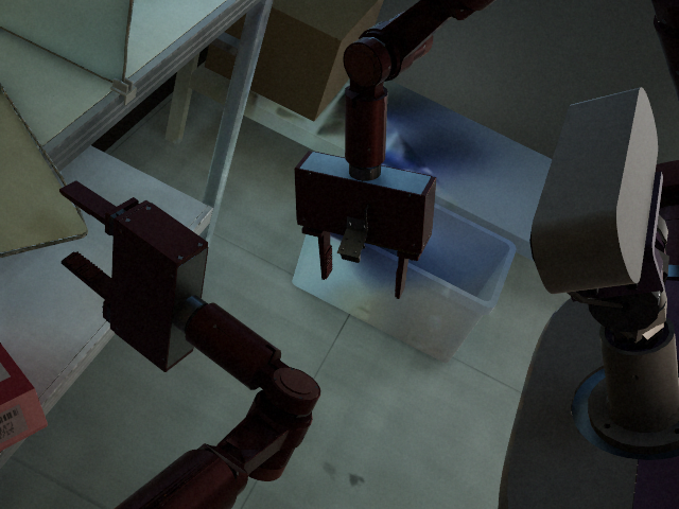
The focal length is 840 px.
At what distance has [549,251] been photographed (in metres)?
0.40

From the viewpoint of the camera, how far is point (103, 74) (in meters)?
1.12

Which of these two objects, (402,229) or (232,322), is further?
(402,229)

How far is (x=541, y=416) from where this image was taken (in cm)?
55.8

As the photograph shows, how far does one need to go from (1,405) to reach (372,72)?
33.81 inches

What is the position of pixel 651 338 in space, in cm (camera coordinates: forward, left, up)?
(49.6, -18.4, -5.0)

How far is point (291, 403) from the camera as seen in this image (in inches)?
30.41

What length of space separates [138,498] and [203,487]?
54 millimetres

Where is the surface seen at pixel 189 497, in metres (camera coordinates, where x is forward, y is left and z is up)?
(0.628, 0.112, -0.182)

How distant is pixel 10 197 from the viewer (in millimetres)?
910

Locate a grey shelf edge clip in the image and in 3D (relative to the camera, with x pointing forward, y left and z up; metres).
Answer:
(121,90), at (1.111, 0.288, 0.216)

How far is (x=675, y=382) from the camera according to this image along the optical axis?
0.51 m

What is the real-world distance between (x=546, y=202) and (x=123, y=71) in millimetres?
805

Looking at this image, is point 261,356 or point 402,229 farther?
point 402,229

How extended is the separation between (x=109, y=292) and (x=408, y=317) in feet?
4.22

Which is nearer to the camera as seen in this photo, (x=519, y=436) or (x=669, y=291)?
(x=519, y=436)

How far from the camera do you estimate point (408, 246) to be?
0.99 metres

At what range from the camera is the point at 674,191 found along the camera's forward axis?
82.4 centimetres
